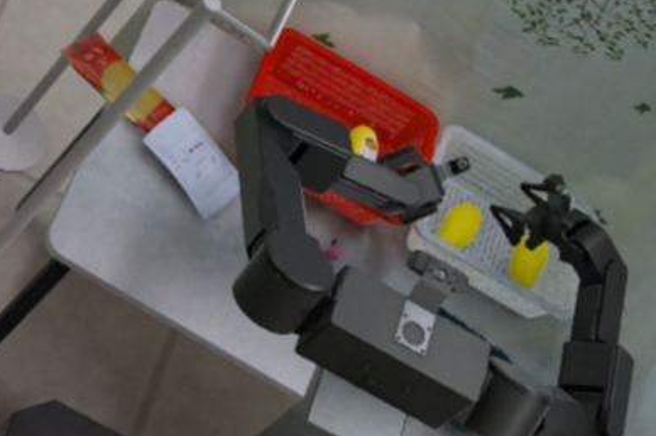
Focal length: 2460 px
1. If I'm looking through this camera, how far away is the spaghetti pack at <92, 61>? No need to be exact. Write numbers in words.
fourteen feet
